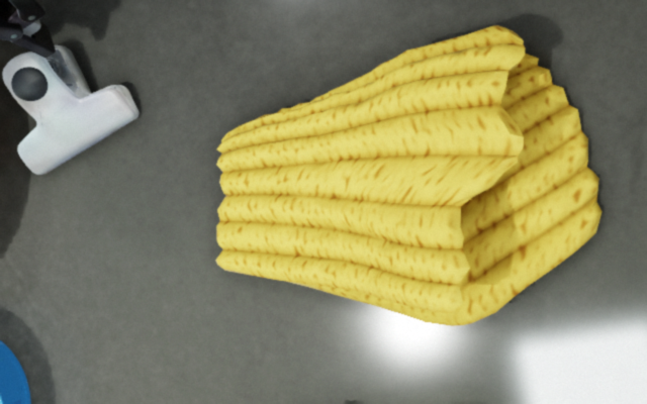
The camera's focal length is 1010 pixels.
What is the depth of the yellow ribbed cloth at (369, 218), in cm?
57.0
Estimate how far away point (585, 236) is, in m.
0.544
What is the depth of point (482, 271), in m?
0.555
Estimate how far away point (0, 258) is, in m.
0.694
